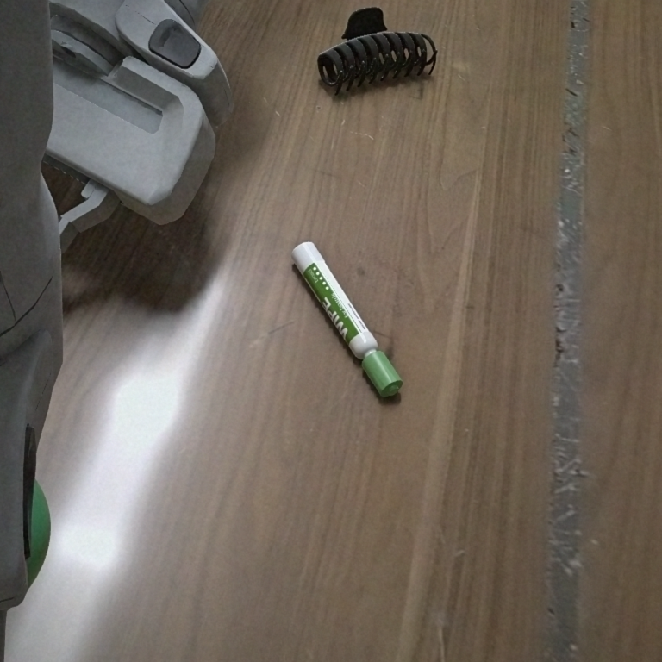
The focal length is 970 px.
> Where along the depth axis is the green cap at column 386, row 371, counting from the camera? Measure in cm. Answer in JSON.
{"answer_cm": 60.4}
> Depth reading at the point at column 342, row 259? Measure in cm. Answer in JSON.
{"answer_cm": 68.0}
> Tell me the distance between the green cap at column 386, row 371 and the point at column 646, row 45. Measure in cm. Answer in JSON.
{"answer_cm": 52.7}
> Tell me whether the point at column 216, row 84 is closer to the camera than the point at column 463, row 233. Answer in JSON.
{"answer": true}
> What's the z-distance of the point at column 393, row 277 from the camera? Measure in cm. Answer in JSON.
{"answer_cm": 67.9}
